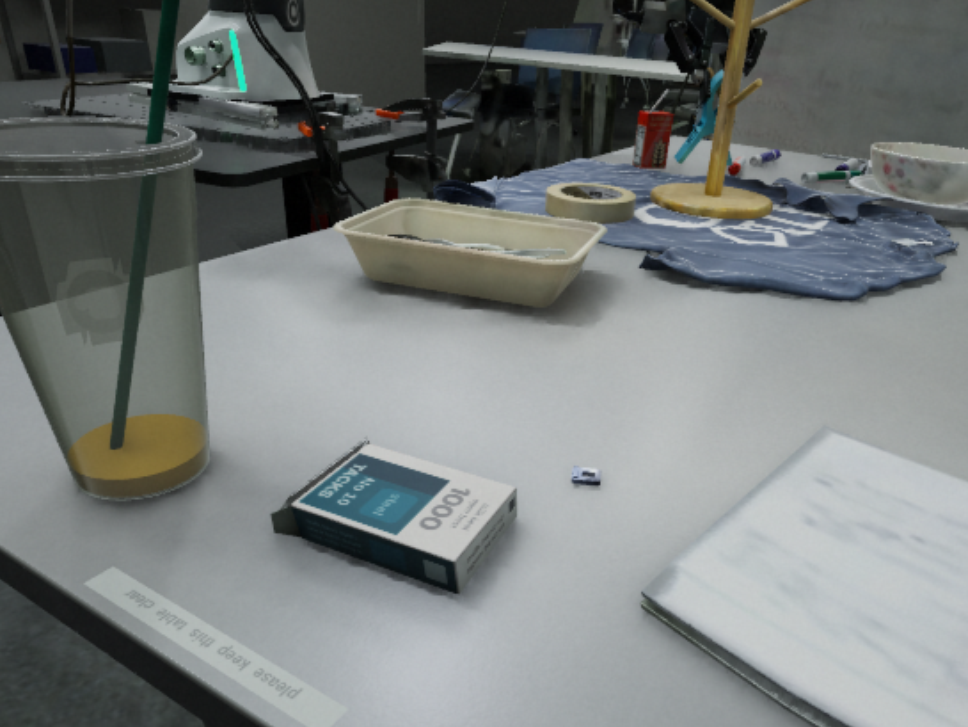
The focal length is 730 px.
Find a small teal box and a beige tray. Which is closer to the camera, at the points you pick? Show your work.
Small teal box: pixel (357, 521), depth ≈ 32.4 cm
Beige tray: pixel (386, 258), depth ≈ 63.6 cm
Compare the depths: 32.4 < 63.6
Answer: small teal box
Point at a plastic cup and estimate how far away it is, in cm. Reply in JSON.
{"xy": [89, 356], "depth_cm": 31.8}
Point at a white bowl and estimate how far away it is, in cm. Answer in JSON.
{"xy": [956, 185], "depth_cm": 100.5}
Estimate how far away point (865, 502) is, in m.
0.390
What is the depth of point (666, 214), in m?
0.943
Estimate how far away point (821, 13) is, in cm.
185.7
